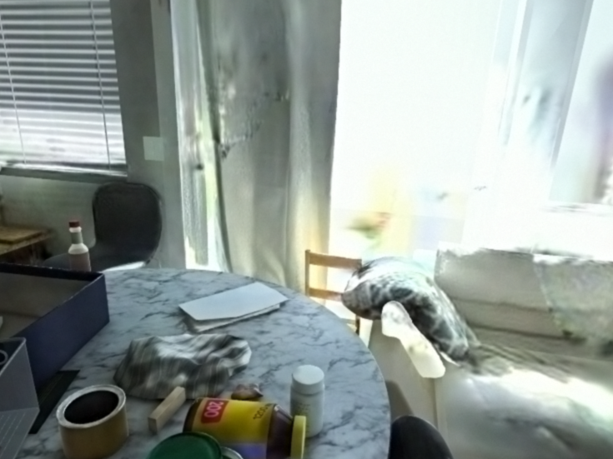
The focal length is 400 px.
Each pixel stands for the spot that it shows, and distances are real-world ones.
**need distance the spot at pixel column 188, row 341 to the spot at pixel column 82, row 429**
roughly 0.290 m

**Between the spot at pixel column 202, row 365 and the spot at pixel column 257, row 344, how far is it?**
About 0.145 m.

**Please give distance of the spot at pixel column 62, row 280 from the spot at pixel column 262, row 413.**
Close to 0.588 m.

